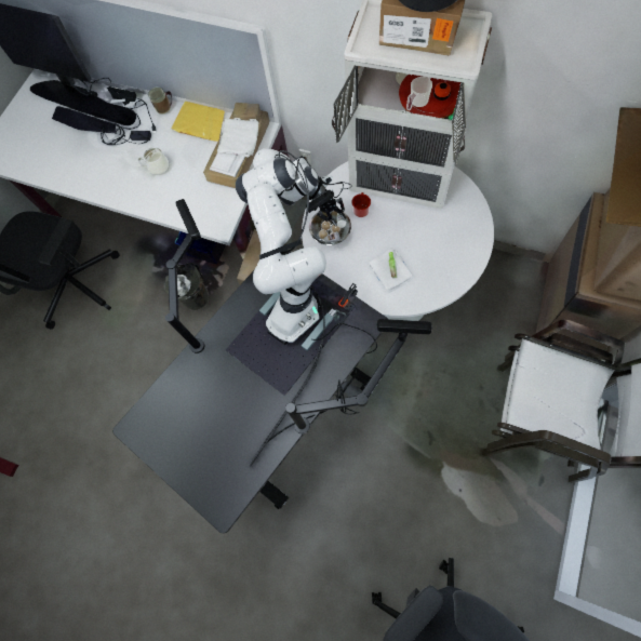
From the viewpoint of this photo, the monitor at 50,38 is 253 centimetres away.
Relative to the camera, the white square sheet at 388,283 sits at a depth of 234 centimetres.
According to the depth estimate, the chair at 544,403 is 231 centimetres from the camera.
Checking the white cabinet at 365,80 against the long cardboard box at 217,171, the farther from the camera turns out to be the long cardboard box.
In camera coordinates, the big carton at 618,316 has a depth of 234 centimetres.
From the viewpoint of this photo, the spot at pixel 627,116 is 193 centimetres away.
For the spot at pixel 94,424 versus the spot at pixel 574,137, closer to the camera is the spot at pixel 574,137.
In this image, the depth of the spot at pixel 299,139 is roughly 286 centimetres.
